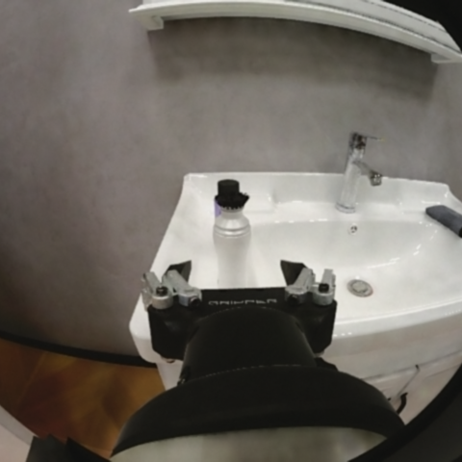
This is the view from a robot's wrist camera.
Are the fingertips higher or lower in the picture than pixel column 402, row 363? higher
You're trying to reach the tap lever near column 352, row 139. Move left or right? right
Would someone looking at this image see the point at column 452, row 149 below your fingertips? no
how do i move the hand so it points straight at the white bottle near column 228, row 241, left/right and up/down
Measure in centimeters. left: 0.7cm, then up: 1.2cm
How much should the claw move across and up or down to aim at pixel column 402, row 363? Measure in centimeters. right: 25.7cm, then down: 18.0cm
